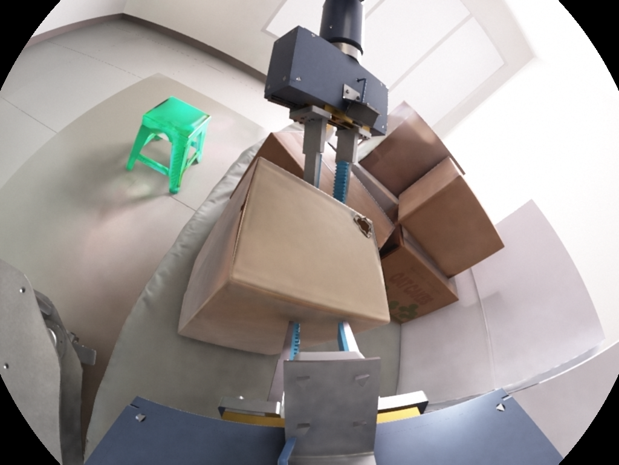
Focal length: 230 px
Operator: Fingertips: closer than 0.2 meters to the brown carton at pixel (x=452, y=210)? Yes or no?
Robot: no
